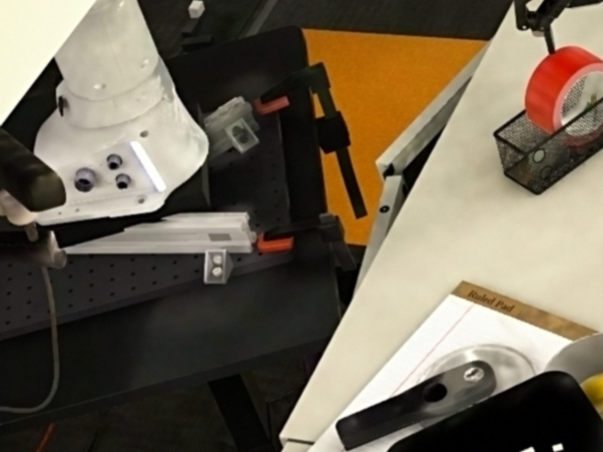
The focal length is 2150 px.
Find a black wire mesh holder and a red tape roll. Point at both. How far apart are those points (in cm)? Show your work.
Black wire mesh holder: at (574, 119), depth ≈ 233.2 cm
Red tape roll: at (552, 95), depth ≈ 231.5 cm
Difference in the image plane ≈ 3.6 cm
Depth difference = 233.2 − 231.5 = 1.7 cm
Straight-line distance = √(difference in the image plane² + depth difference²) = √(3.6² + 1.7²) = 4.0 cm
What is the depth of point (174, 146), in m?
2.469
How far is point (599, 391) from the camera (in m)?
1.922
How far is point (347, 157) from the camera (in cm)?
275.2
